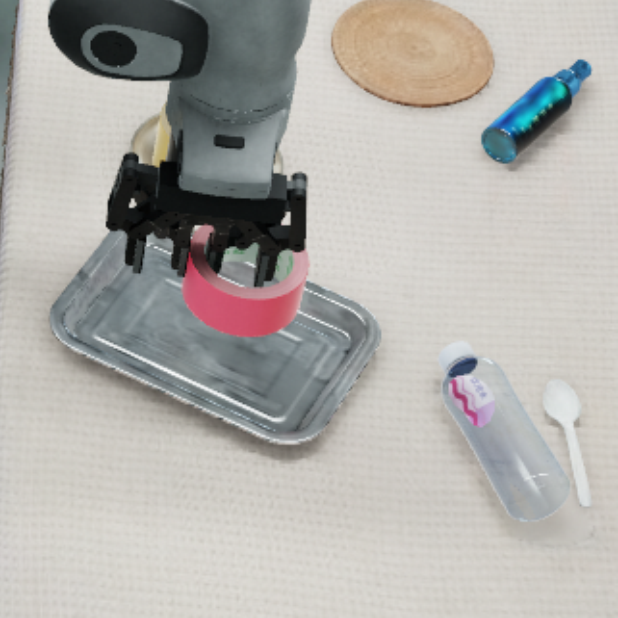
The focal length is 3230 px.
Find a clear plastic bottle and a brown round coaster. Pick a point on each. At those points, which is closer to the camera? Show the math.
Clear plastic bottle: at (513, 466), depth ≈ 267.0 cm
Brown round coaster: at (403, 47), depth ≈ 309.6 cm
Depths: 267.0 < 309.6
Answer: clear plastic bottle
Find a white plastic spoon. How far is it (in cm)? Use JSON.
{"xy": [563, 409], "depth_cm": 278.9}
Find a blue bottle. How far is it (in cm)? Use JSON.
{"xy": [518, 139], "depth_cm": 297.8}
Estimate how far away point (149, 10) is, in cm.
218.7
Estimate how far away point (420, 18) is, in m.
3.128
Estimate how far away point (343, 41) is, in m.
3.094
